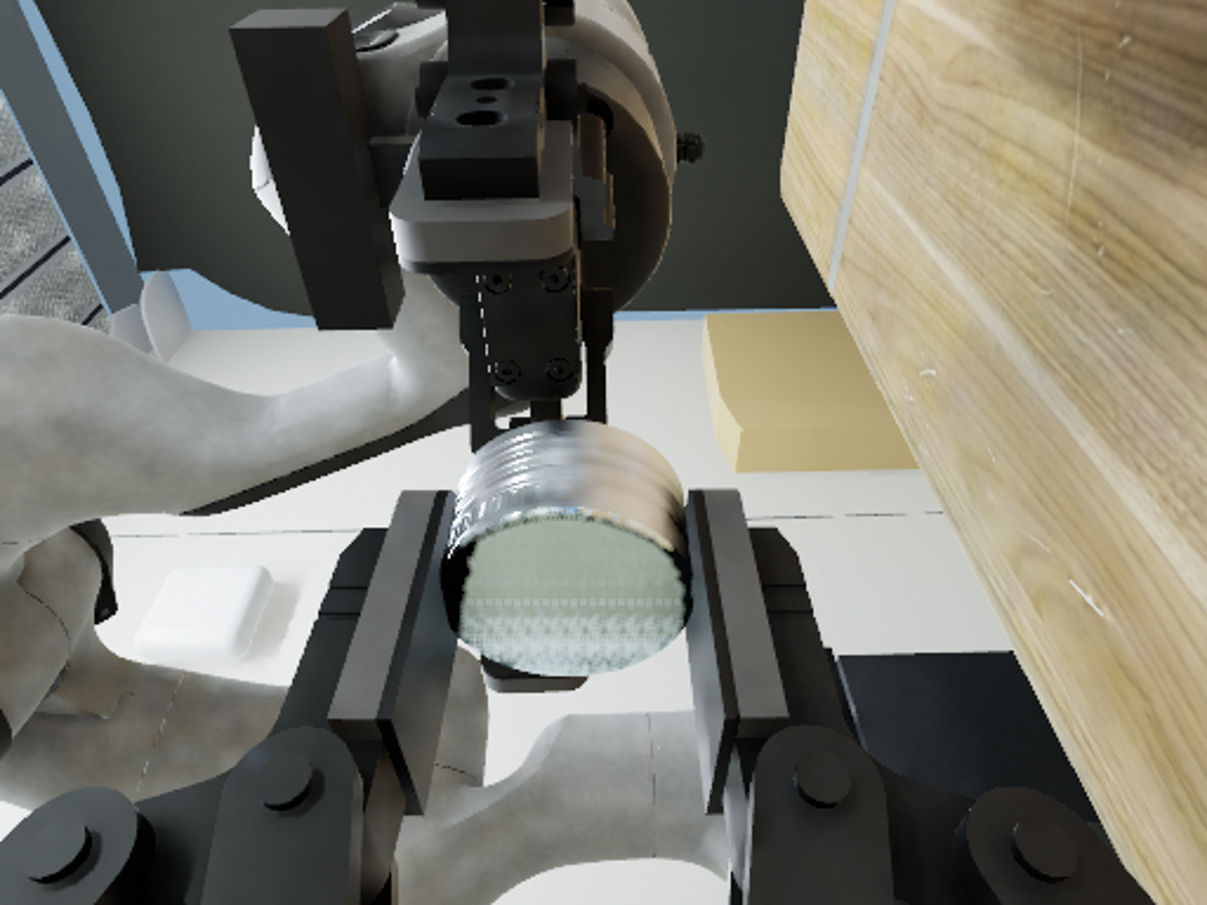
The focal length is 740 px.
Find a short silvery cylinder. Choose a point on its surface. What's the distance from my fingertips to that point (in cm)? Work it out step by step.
Where the fingertips would meet: at (571, 562), depth ~ 10.7 cm
Short silvery cylinder: at (526, 588), depth ~ 9.8 cm
Forward = object depth - fingertip depth = 9.8 - 10.7 = -0.9 cm
Right of the fingertips ~ -0.6 cm
Down from the fingertips ~ 0.2 cm
Distance = sqrt(forward**2 + right**2 + down**2) = sqrt((-0.9)**2 + (-0.6)**2 + 0.2**2) = 1.1 cm
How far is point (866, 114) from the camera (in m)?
0.525
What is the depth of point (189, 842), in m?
0.071
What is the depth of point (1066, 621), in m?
0.312
